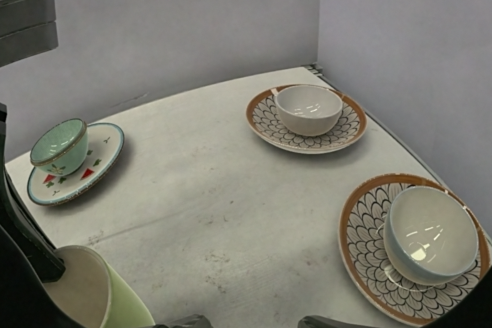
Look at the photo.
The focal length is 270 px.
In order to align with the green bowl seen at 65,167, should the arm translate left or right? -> left
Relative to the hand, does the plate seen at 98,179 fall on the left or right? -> left
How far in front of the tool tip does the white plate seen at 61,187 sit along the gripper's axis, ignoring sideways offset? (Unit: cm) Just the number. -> 26.9
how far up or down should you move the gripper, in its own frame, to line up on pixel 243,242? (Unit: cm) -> down 8.1
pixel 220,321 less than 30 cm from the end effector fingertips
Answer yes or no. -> Yes
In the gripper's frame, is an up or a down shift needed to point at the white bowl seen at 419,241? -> down
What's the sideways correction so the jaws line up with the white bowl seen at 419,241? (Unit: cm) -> right 20.3
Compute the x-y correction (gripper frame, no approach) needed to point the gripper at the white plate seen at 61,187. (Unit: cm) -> left 32.5 / down 3.9
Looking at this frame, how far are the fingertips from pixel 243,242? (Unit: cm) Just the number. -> 20.5
